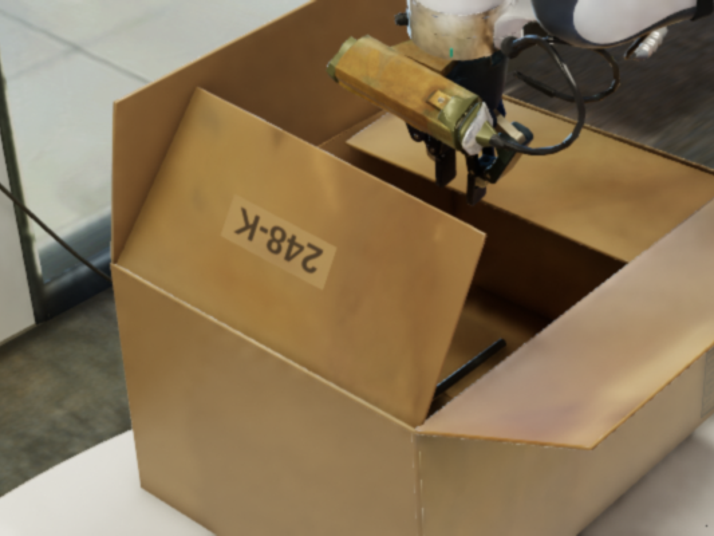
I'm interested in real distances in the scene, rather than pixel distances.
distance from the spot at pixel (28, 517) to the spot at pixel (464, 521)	0.46 meters.
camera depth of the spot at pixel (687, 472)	1.60 meters.
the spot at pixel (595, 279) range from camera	1.72 meters.
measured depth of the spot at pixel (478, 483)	1.36 meters.
